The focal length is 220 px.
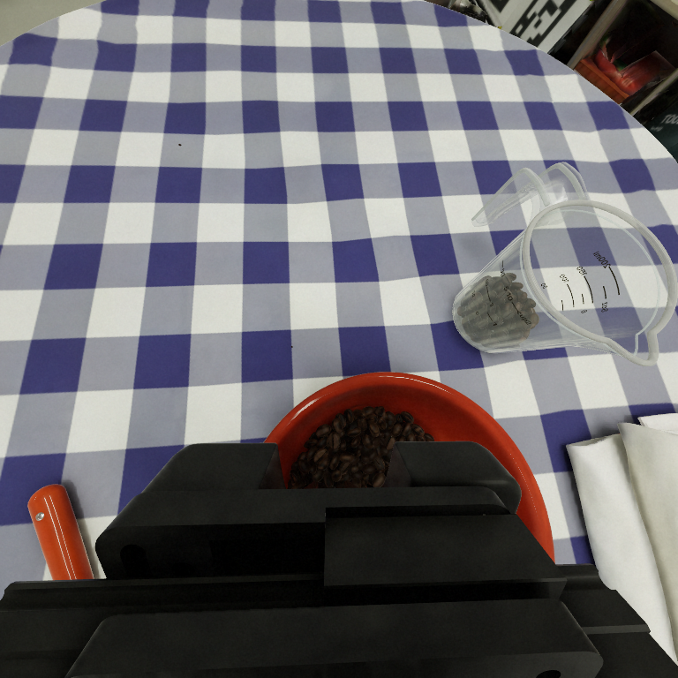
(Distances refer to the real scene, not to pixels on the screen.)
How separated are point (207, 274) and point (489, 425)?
23.9 cm

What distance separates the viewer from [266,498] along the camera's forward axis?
0.034m

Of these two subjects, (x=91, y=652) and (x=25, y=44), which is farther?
(x=25, y=44)

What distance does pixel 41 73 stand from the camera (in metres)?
0.240

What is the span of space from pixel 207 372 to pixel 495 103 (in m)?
0.427

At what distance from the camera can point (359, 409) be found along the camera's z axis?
0.162 metres

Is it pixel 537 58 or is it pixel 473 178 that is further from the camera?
pixel 537 58

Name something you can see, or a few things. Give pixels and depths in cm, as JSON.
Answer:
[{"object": "spoon", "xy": [52, 505], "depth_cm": 14.4}, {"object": "clear plastic measuring cup", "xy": [601, 265], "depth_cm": 14.4}]

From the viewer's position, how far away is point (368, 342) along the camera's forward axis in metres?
0.190

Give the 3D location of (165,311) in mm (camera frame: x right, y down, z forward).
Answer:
(-147, -24, 188)

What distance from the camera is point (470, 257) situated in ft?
0.698

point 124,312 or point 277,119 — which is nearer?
point 124,312

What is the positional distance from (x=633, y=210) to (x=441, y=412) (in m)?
0.317

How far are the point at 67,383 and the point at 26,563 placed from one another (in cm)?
11.7

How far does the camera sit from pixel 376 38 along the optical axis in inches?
10.88

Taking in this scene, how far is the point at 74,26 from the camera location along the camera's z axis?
0.847ft

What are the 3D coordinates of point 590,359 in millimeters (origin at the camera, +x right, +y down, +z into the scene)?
(221, 18, 195)

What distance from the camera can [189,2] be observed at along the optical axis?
0.277 metres
